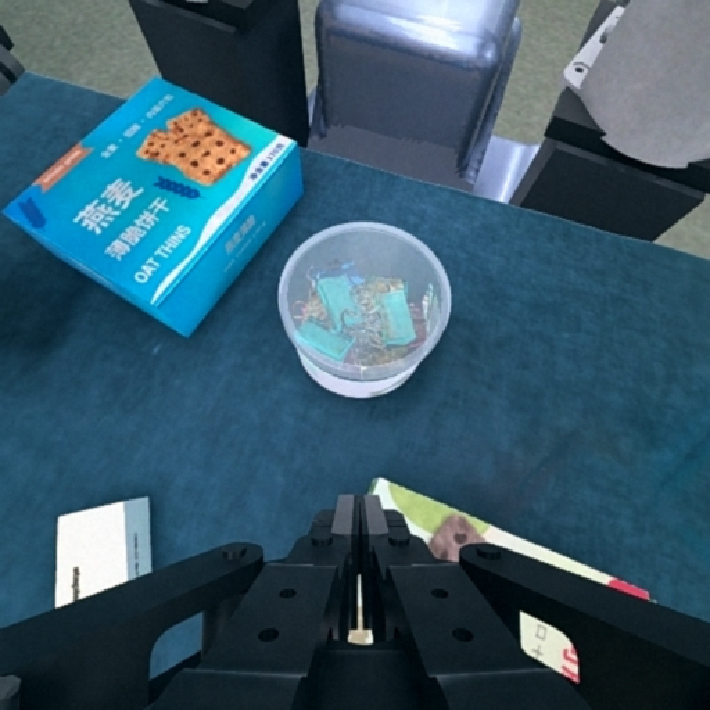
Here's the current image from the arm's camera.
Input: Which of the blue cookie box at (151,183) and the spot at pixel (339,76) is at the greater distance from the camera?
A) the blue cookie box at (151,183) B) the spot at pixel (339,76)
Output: B
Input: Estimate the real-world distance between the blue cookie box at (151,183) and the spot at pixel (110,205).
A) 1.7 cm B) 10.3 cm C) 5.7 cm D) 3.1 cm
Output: D
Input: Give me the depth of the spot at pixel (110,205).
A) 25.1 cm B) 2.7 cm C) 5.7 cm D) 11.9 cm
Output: A
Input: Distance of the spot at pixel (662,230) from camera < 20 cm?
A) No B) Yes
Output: A
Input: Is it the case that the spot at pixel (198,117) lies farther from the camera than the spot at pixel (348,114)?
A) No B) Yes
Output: A
